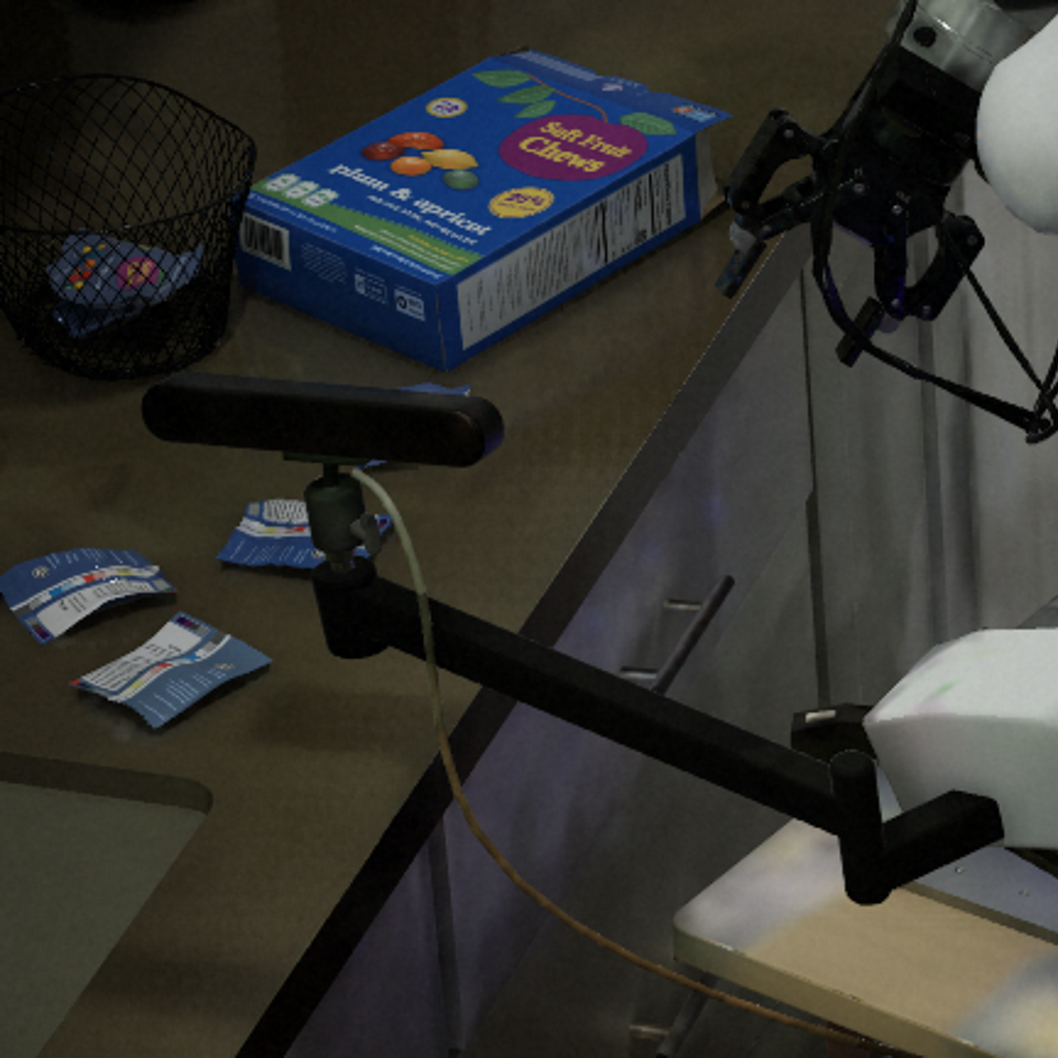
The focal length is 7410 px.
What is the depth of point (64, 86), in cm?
430.1
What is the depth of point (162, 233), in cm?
415.2
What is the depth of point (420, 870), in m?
3.905
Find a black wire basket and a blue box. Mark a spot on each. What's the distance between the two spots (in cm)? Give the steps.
Black wire basket: at (209, 290), depth: about 420.7 cm
Blue box: at (437, 231), depth: about 422.9 cm
Gap in the image plane: about 13.2 cm
Depth gap = 422.9 - 420.7 = 2.2 cm
Total distance = sqrt(gap in the image plane^2 + depth gap^2) = sqrt(13.2^2 + 2.2^2) = 13.4 cm
